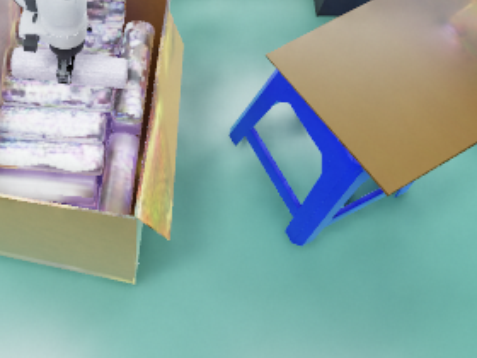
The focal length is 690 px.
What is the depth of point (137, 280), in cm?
164.0
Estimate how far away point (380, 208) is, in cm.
173.1
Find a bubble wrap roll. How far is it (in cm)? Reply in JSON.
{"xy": [101, 72], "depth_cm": 146.9}
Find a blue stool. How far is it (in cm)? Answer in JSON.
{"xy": [346, 179], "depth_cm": 135.8}
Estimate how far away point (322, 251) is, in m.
1.681
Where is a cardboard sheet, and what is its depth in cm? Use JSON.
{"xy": [448, 65], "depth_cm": 138.7}
